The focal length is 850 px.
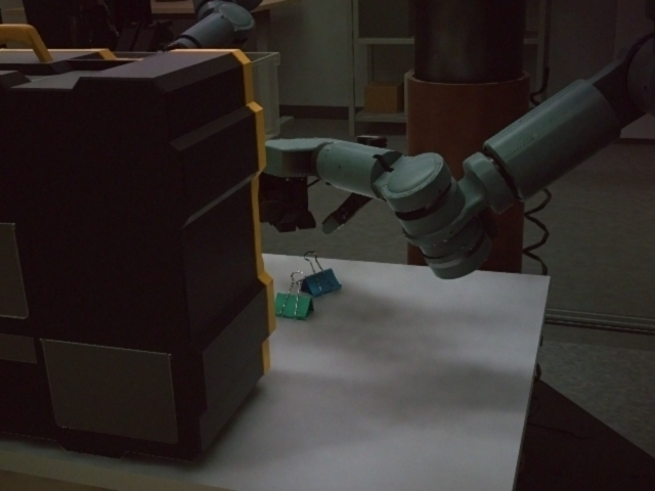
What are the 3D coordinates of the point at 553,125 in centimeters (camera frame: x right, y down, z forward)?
(19.9, -10.6, 74.6)

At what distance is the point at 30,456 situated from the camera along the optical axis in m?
0.705

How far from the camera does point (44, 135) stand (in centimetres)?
60.7

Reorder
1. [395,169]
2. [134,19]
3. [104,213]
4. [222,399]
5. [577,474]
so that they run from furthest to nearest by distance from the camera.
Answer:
[134,19]
[577,474]
[395,169]
[222,399]
[104,213]

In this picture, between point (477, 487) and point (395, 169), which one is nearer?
point (477, 487)

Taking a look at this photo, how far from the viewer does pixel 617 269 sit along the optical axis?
2.750 meters

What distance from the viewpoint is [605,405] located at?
77.21 inches

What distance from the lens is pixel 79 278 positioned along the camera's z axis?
2.100ft

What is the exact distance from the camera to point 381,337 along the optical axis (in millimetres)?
892

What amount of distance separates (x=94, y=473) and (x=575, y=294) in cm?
210.8

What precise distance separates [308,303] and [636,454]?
64.5cm

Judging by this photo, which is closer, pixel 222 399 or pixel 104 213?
pixel 104 213

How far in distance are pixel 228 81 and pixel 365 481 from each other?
12.96 inches

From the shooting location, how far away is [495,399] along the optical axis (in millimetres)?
764

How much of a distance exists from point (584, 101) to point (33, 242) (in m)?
0.478

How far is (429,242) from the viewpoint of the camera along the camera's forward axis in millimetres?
759

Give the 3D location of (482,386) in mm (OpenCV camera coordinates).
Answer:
(144, 131, 787)

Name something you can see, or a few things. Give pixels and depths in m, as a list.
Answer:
- green binder clip [287, 310]: 0.946 m
- blue binder clip [329, 281]: 1.011 m
